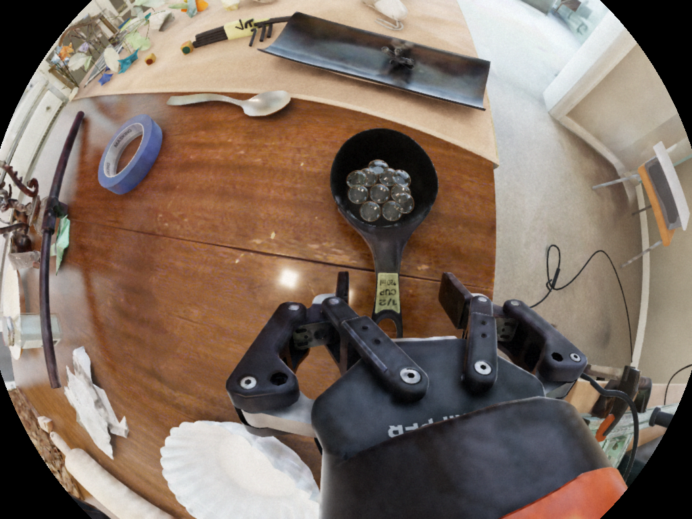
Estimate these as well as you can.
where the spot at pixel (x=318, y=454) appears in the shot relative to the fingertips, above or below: below
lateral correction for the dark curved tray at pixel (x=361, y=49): left
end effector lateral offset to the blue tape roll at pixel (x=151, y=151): left: 265 millimetres
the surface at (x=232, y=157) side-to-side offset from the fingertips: left: 150 millimetres
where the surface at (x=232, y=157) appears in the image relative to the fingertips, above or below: above
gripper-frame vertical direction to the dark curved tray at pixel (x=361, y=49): up
